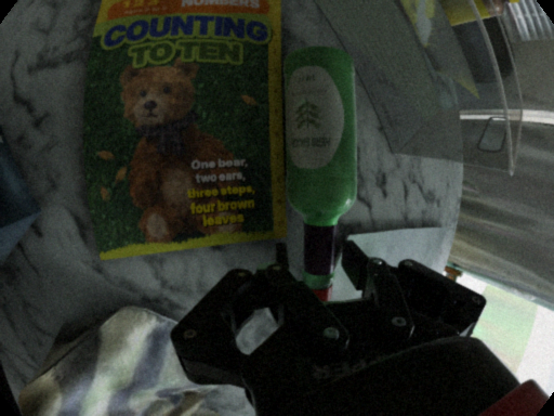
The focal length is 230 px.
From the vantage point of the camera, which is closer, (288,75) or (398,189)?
(288,75)

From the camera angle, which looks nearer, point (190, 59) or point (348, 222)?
point (190, 59)

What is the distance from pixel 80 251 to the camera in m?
0.113

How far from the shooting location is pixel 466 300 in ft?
0.238

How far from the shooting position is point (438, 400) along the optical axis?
2.1 centimetres

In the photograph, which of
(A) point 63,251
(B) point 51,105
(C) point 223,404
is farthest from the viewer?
(C) point 223,404

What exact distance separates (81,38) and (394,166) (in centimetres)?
29.6

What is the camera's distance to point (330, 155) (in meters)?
0.124

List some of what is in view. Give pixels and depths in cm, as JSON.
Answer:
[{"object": "green bottle", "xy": [327, 179], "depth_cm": 12.8}, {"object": "book", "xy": [175, 137], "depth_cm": 12.5}]

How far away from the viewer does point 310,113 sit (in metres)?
0.121

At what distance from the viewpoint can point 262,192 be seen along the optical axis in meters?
0.150

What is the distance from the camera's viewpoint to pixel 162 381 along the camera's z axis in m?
0.126

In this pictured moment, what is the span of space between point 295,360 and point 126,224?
0.402ft

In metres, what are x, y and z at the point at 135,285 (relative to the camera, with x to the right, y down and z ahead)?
(-0.100, 0.055, 0.134)

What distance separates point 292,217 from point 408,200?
0.155m

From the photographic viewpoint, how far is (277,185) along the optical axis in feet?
0.497

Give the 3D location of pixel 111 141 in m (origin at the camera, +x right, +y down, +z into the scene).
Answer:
(-0.099, -0.040, 0.108)

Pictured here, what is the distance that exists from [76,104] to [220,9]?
0.375 ft
